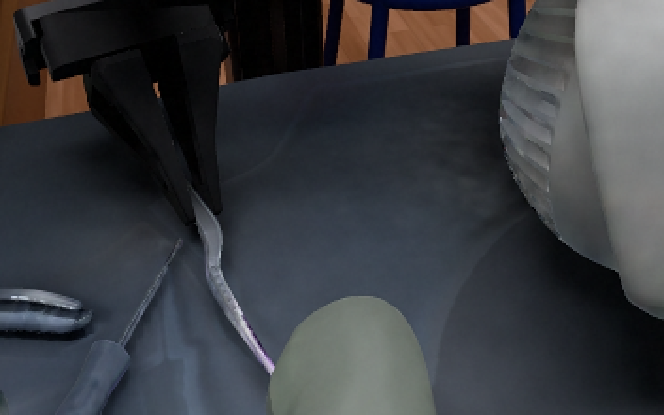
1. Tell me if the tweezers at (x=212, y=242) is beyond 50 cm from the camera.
No
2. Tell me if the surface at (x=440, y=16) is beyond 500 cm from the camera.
No
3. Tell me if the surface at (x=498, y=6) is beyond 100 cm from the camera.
Yes
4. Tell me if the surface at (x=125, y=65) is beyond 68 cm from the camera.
No
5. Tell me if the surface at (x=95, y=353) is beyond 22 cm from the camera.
Yes
